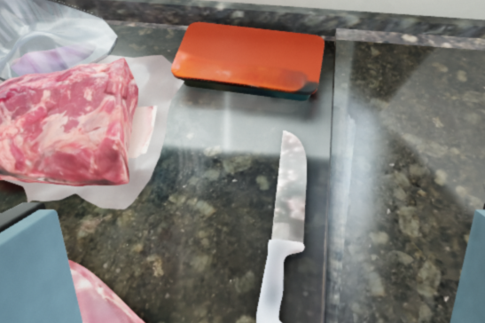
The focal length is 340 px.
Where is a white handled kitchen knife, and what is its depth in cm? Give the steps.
Pixel: (288, 216)
Edge pixels: (272, 233), (303, 237)
Apparent size = √((303 - 272)² + (237 - 233)²) = 31 px
Real size ≈ 4.6 cm
Depth = focal length × real size / apparent size = 340 × 4.6 / 31 = 50.5 cm
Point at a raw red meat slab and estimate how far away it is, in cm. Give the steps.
Pixel: (81, 128)
Edge pixels: (62, 71), (62, 185)
Apparent size = 185 - 71 = 114 px
Real size ≈ 18.7 cm
Depth = focal length × real size / apparent size = 340 × 18.7 / 114 = 55.8 cm
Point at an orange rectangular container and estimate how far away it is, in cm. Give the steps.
Pixel: (298, 98)
Edge pixels: (183, 83), (308, 98)
Apparent size = √((308 - 183)² + (98 - 83)²) = 126 px
Real size ≈ 23.4 cm
Depth = focal length × real size / apparent size = 340 × 23.4 / 126 = 63.1 cm
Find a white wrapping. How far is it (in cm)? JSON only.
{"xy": [143, 157], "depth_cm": 57.3}
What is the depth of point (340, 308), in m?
0.451
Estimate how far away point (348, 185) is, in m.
0.532
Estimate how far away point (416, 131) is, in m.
0.576
